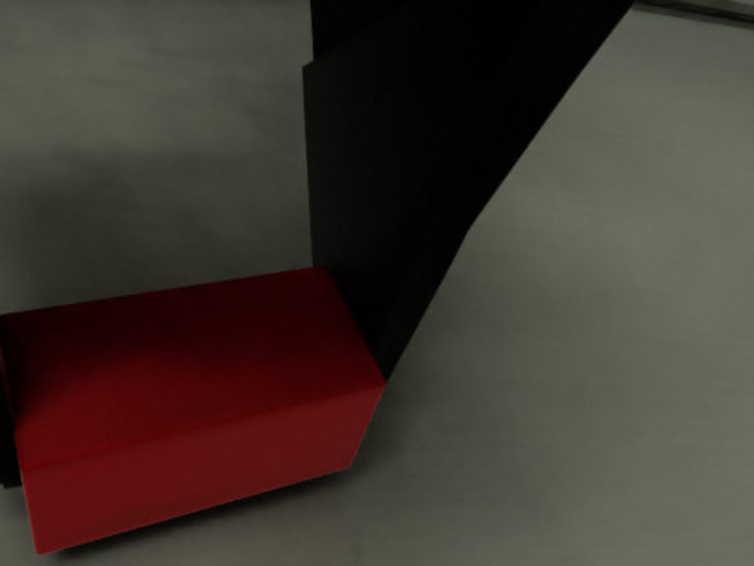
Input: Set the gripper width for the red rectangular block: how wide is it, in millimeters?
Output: around 34 mm
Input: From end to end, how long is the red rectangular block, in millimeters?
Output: around 49 mm
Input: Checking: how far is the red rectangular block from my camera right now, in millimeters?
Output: around 111 mm
